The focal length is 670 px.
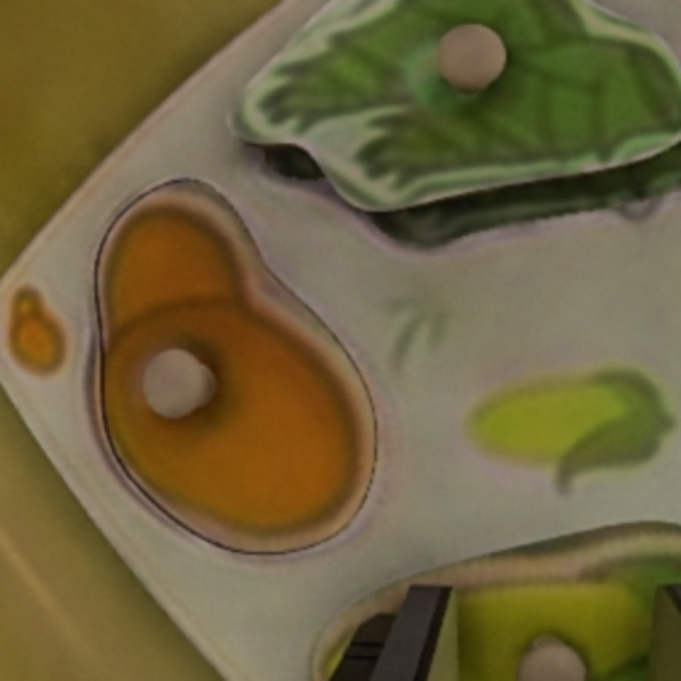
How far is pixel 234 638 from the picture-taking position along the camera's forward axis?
0.110m

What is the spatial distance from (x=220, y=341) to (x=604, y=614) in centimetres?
8.0

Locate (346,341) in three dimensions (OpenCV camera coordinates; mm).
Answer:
(1, 0, 111)

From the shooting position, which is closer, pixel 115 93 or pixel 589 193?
pixel 589 193

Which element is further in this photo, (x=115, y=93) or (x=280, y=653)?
(x=115, y=93)

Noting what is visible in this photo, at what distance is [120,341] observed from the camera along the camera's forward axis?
120 mm

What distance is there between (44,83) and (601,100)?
0.120 meters

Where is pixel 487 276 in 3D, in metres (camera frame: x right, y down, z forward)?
(0.023, -0.011, 0.107)

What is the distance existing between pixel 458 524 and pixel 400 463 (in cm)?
1.4

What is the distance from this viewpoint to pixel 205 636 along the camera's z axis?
11.1cm

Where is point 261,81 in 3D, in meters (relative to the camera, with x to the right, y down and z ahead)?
(-0.016, -0.046, 0.114)

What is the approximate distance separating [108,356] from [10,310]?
0.027 meters

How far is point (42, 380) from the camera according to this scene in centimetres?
12.4

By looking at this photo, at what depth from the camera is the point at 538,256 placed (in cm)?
10.6

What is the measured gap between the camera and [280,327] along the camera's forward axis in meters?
0.114

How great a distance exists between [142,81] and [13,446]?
0.260 ft

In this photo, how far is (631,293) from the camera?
0.334 feet

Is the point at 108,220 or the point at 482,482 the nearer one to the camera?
the point at 482,482

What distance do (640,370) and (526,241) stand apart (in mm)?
28

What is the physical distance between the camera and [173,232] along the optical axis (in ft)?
0.394

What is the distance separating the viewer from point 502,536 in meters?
0.102
